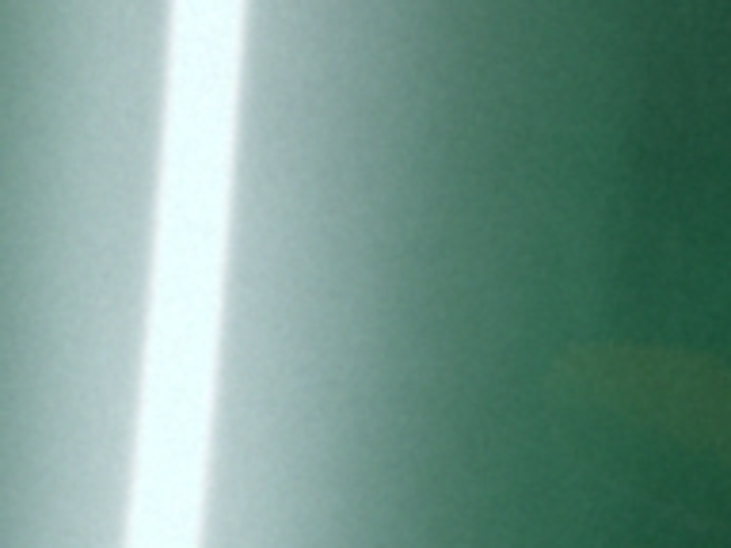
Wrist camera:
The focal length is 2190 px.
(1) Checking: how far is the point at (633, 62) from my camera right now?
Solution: The range from the camera to the point at (633, 62) is 0.147 metres.
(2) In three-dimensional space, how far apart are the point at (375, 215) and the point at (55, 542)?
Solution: The straight-line distance between the point at (375, 215) and the point at (55, 542) is 0.035 metres.
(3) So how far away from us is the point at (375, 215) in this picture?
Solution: The point at (375, 215) appears at a camera distance of 0.154 metres.
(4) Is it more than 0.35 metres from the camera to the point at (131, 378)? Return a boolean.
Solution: false
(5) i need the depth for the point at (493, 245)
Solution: In camera coordinates, the point at (493, 245) has a depth of 0.152 metres.
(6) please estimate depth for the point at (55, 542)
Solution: Relative to the camera, the point at (55, 542) sits at a depth of 0.164 metres.
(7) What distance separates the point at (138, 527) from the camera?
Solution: In this image, the depth of the point at (138, 527) is roughly 0.162 metres.
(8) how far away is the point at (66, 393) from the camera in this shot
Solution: Seen from the camera, the point at (66, 393) lies at a depth of 0.162 metres.
